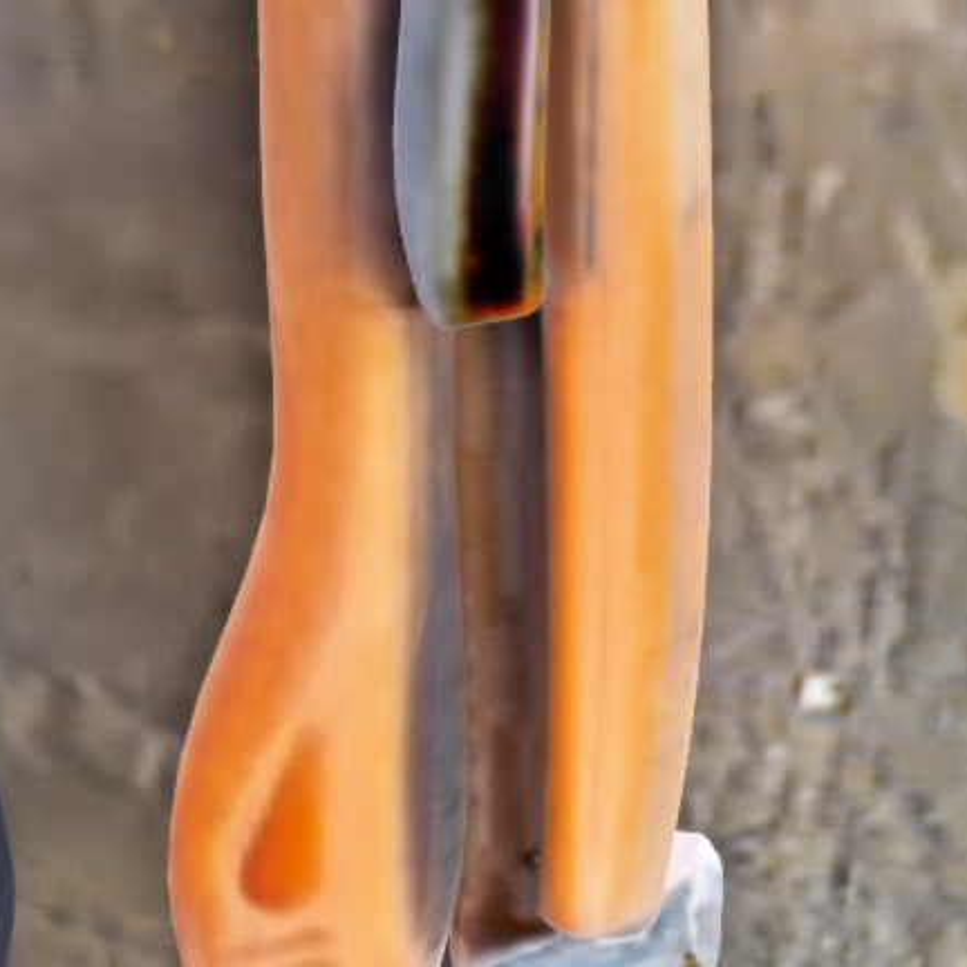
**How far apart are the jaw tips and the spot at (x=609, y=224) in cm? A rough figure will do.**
It's 5 cm.

